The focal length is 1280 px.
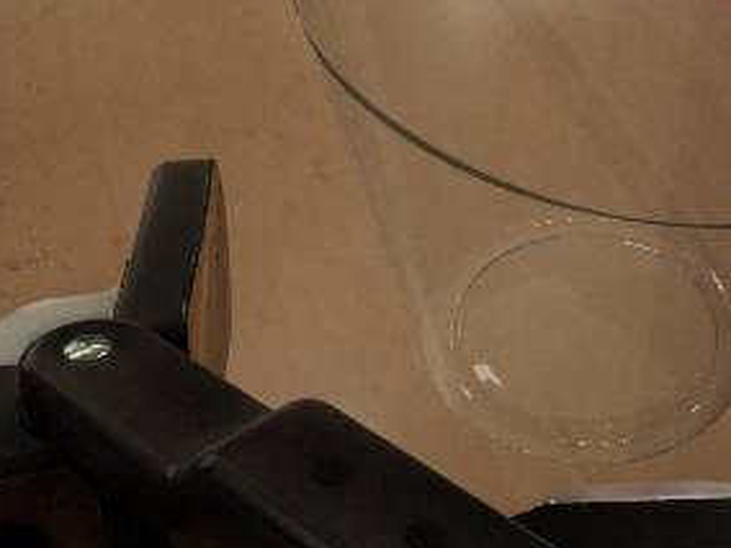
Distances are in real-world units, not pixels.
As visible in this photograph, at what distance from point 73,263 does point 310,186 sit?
44 mm

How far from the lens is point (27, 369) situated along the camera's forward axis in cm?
10.4

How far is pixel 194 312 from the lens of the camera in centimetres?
11.9

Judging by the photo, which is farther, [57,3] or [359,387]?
[57,3]

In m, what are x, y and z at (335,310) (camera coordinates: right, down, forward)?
(-0.005, 0.006, 0.212)

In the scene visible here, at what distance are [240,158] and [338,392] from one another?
0.059 meters

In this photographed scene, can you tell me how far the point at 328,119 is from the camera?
0.244 metres

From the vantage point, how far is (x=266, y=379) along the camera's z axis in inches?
8.02

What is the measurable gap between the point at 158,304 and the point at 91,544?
2.2 centimetres

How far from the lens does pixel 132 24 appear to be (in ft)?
0.889

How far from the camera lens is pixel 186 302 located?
4.58 inches

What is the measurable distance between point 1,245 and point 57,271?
13mm

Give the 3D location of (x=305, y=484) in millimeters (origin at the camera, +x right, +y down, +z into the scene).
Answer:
(-4, 14, 83)

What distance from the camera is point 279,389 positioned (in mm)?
202

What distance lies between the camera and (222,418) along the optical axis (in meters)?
0.096

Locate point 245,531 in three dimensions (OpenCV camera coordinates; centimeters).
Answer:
(-0.8, 1.7, 8.3)

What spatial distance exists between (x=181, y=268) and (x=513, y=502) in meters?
0.080

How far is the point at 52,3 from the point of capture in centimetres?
27.9

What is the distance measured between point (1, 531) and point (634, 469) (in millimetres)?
106
